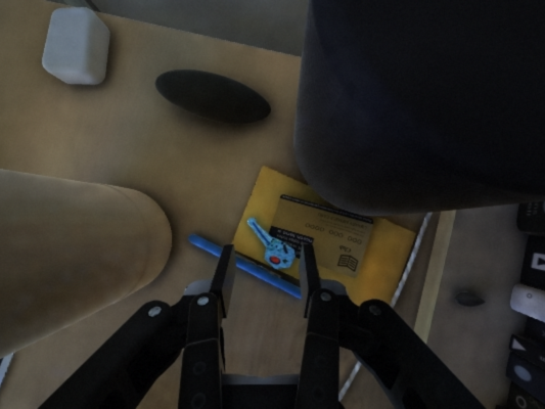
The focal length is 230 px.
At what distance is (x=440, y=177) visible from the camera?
2.75 inches

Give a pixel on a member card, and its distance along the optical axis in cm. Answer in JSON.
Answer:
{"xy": [331, 232], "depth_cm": 20.6}

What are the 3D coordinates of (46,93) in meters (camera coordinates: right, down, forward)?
(-0.216, -0.106, 0.228)

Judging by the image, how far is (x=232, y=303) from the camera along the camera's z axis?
211 mm

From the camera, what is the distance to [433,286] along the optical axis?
0.194 m

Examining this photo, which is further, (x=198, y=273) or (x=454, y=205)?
(x=198, y=273)

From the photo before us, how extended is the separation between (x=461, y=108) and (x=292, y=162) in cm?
15.9

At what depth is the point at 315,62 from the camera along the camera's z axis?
0.080 m

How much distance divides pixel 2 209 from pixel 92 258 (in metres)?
0.043

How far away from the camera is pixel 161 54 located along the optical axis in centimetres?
22.6

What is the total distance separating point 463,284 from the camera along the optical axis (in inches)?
7.37

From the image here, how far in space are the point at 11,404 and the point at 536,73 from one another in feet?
1.317

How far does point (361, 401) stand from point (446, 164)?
23.2cm

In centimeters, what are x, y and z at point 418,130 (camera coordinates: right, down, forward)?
(3.9, -2.0, 6.2)

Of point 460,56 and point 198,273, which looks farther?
point 198,273

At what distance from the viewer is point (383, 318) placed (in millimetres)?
92

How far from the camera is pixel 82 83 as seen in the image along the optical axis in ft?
0.728
